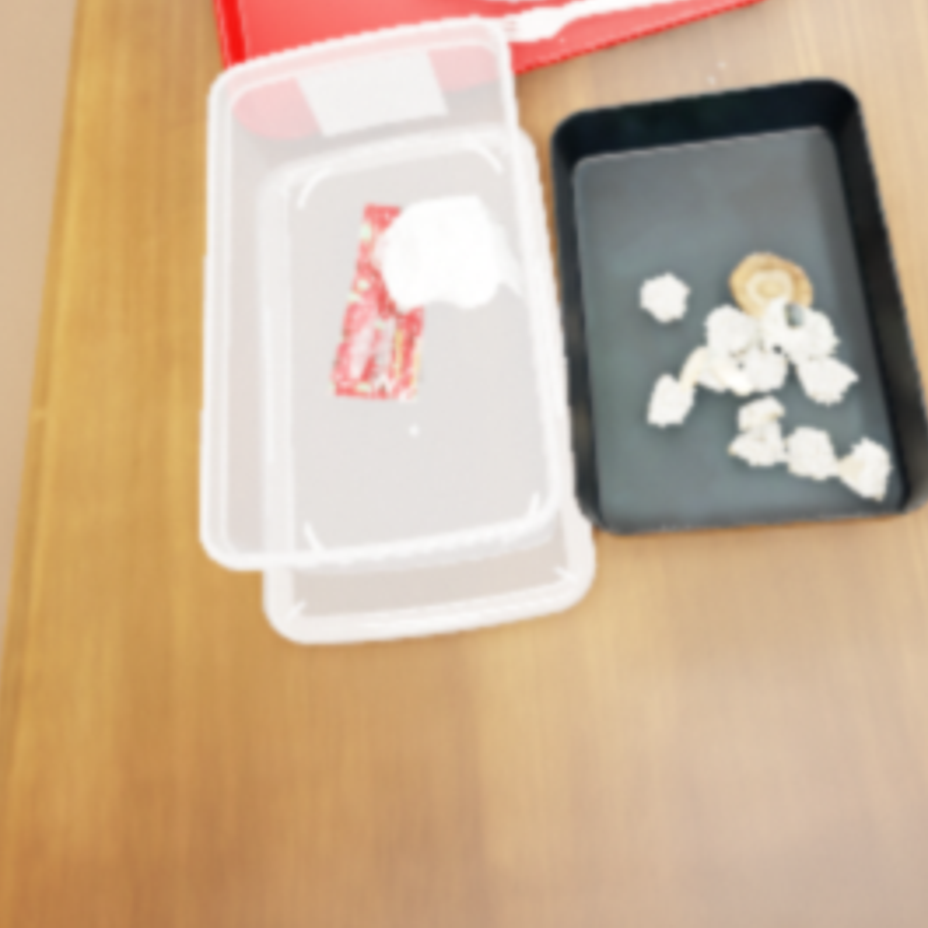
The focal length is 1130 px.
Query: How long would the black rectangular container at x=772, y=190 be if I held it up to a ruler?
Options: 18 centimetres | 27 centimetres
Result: 27 centimetres
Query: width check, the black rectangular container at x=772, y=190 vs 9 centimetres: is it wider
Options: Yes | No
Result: Yes
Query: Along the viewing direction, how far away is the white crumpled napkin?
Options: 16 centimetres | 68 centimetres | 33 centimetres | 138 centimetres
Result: 68 centimetres
